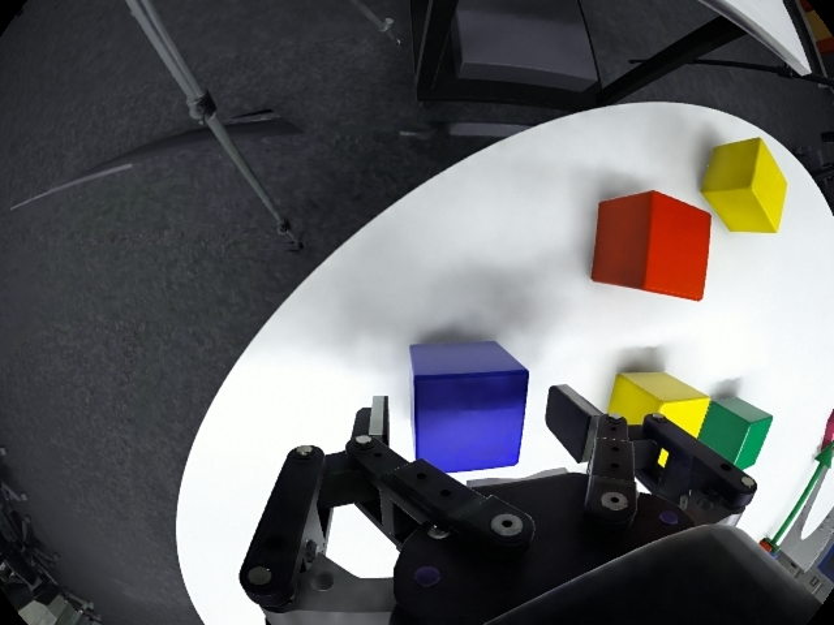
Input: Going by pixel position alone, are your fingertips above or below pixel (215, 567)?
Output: Above
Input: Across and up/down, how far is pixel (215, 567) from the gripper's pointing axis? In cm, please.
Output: Left: 20.2 centimeters, then down: 18.8 centimeters
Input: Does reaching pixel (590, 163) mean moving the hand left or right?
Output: Right
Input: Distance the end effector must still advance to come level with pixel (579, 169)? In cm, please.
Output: Approx. 2.7 centimeters
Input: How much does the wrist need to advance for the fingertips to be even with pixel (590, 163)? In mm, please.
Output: Approx. 27 millimeters
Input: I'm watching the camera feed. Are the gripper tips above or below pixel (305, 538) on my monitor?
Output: Above
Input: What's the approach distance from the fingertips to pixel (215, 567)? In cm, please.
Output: Approx. 2.6 centimeters
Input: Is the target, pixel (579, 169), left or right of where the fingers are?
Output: Right
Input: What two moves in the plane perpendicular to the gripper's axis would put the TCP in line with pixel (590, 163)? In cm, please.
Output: Right: 8.0 centimeters, then up: 12.8 centimeters
